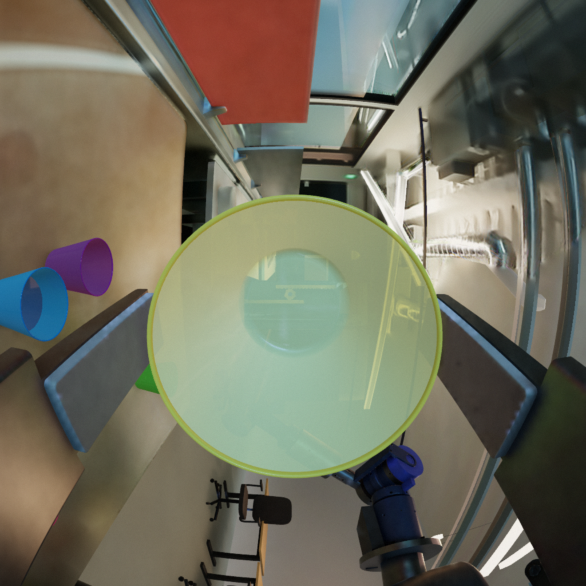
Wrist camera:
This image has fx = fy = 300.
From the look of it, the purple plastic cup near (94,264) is 384 millimetres from the camera.
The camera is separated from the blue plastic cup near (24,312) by 248 millimetres.
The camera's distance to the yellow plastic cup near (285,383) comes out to 131 millimetres.
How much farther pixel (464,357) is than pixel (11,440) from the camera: 34 millimetres.
